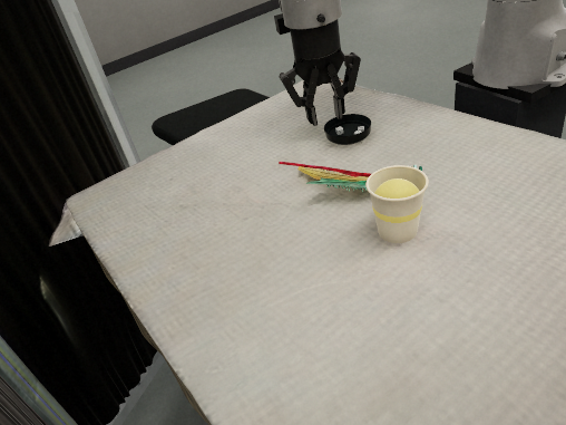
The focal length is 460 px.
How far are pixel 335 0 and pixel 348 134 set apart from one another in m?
0.226

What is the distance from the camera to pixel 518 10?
0.761 m

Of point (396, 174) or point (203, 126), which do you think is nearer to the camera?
point (396, 174)

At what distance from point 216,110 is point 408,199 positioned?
4.040 feet

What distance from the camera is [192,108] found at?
1.709m

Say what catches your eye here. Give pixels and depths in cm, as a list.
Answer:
- feather shuttlecock (315, 173): 73.0 cm
- dice dish (351, 126): 84.0 cm
- white paper cup (397, 208): 54.4 cm

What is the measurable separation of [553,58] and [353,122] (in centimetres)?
34.6

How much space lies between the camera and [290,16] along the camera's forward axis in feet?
2.244

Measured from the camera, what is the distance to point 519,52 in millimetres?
795

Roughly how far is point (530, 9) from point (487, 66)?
0.110 metres

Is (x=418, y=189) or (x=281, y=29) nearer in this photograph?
(x=418, y=189)

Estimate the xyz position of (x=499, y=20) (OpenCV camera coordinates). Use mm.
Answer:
(362, -320, 788)

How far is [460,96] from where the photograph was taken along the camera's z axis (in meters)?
0.915

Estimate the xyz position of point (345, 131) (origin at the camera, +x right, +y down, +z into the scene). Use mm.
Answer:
(112, -145, 831)

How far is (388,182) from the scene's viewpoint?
1.862 feet

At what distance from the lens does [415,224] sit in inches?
22.50

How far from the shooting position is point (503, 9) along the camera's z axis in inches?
30.49

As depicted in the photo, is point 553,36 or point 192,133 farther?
point 192,133
